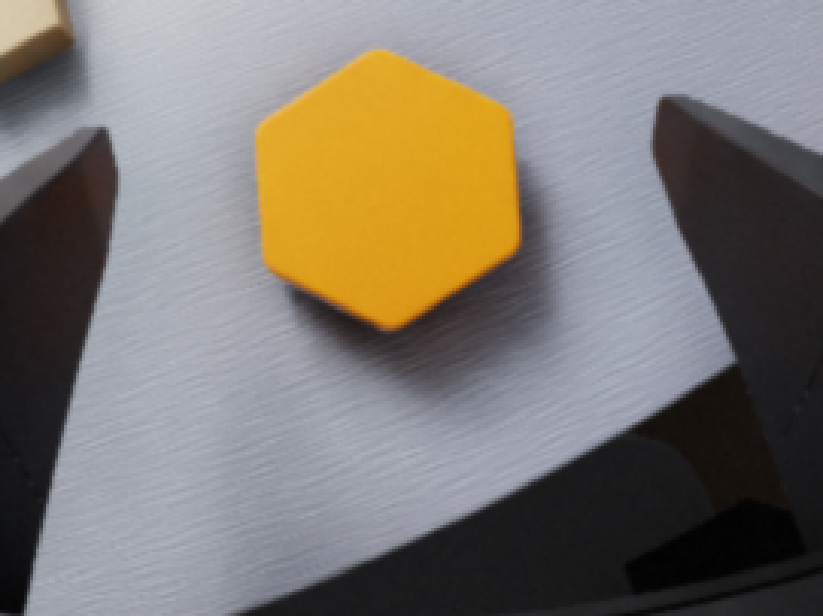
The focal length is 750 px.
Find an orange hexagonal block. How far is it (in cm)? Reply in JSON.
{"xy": [396, 174], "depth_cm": 13.3}
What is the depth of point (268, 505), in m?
0.137
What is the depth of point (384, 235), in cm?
13.1
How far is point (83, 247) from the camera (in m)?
0.100
